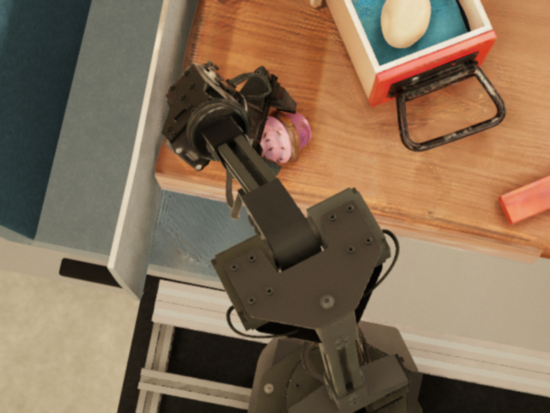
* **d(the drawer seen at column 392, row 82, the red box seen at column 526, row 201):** 17 centimeters.
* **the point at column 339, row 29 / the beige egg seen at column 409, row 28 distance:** 10 centimeters.
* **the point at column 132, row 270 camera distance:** 116 centimeters.
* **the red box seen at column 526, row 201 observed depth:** 112 centimeters.
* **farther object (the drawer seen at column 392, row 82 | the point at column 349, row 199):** The drawer seen at column 392, row 82.
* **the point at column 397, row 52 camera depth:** 111 centimeters.
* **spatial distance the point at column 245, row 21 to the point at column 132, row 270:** 26 centimeters.
